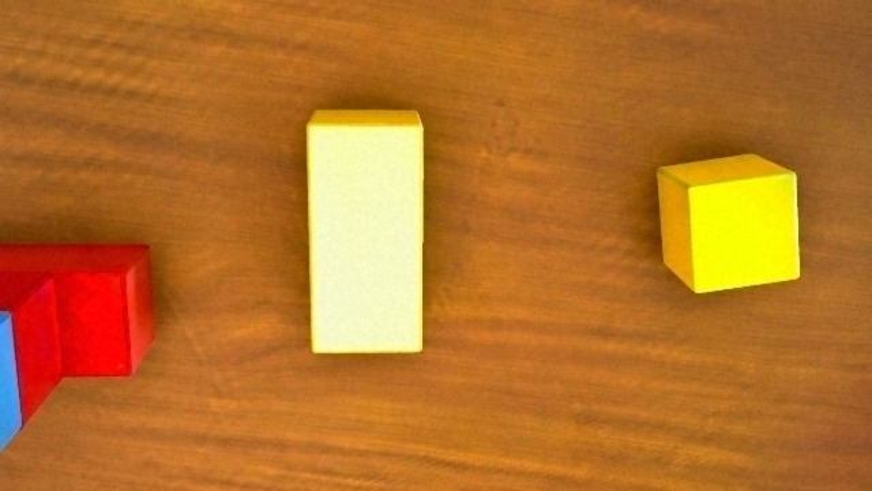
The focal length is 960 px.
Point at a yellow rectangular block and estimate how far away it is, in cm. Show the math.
Location: (368, 243)
Opposite edges: (365, 110), (365, 353)
Span in pixels = 353 − 110 = 243 px
Real span ≈ 6.4 cm
Distance = focal length × real span / span in pixels = 960 × 6.4 / 243 = 25.3 cm
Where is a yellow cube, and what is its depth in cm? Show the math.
Location: (741, 213)
Opposite edges: (660, 232), (796, 213)
Span in pixels = √((796 − 660)² + (232 − 213)²) = 137 px
Real span ≈ 3.9 cm
Distance = focal length × real span / span in pixels = 960 × 3.9 / 137 = 27.3 cm
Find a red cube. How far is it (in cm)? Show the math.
Location: (40, 293)
Opposite edges: (25, 271), (37, 410)
Span in pixels = √((37 − 25)² + (410 − 271)²) = 140 px
Real span ≈ 3.4 cm
Distance = focal length × real span / span in pixels = 960 × 3.4 / 140 = 23.3 cm
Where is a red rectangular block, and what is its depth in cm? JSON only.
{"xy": [104, 336], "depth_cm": 24.9}
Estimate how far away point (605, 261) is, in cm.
28.3
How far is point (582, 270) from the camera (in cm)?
28.4
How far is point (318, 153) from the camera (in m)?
0.241
